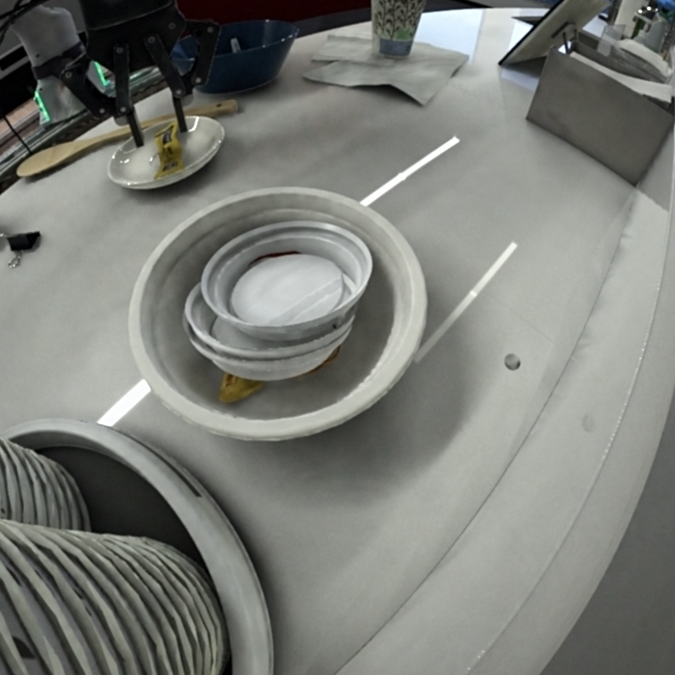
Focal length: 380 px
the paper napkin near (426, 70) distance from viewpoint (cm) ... 45.4
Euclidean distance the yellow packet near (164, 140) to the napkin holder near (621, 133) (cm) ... 50.2
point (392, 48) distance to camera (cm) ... 45.3
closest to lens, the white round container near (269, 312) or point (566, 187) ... white round container near (269, 312)
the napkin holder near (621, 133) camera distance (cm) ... 31.1
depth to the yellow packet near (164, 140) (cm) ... 32.3
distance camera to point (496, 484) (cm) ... 18.7
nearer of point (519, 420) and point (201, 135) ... point (519, 420)
